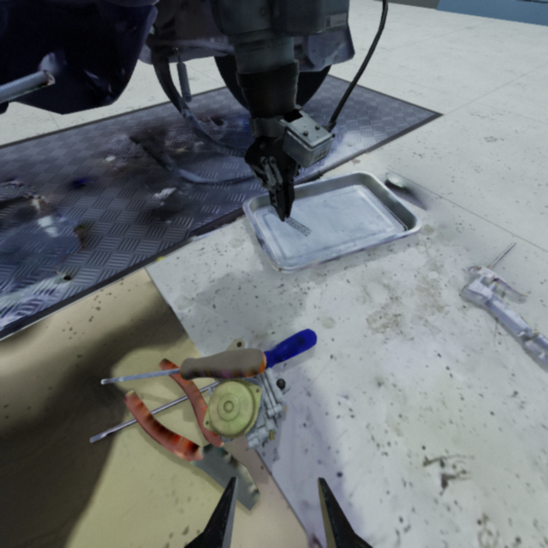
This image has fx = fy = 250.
Query: to point at the silver air blow gun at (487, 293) how must the gripper move in left right and up down
I need it in inches. Round it. Digits only. Count right and down as positive.
Result: (13, -2)
Query: What's the lateral misalignment of the blue handled screwdriver at (309, 336) relative to the jaws (inches)? Round it. Digits only. Count right as positive.
Result: 2
Query: how far do the fingers have to go forward to get to the blue handled screwdriver at (309, 336)
I need it in inches. Round it. Digits only.
Result: 9
